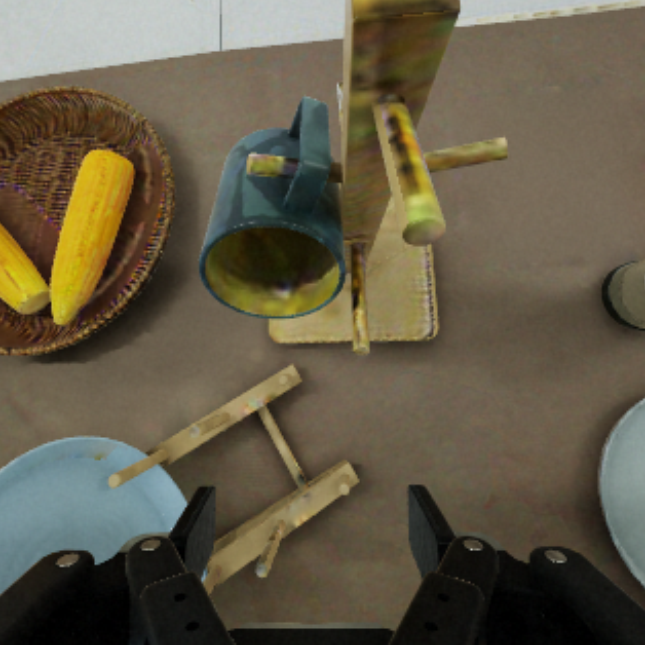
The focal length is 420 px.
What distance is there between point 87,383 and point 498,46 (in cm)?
56.6

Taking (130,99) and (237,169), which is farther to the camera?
(130,99)

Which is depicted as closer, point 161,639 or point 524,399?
point 161,639

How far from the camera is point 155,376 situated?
0.430 m

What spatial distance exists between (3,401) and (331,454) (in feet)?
1.099

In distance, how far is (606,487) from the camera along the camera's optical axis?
0.396m

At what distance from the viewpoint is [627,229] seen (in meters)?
0.412

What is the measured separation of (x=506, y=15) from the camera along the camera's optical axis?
435 mm

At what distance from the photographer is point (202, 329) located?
0.431 meters

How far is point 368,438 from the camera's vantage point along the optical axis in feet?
1.362

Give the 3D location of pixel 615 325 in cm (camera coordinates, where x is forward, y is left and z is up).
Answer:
(40.8, -27.2, 0.4)

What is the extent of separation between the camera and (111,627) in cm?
11.3

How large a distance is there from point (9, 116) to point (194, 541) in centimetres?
51.9

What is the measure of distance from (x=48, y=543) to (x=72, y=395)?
18.1 cm

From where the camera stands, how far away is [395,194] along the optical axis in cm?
9.9

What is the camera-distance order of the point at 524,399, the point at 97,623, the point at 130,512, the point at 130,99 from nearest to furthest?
the point at 97,623 < the point at 130,512 < the point at 524,399 < the point at 130,99

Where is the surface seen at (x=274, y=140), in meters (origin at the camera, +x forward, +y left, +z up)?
(0.238, 0.029, 0.111)
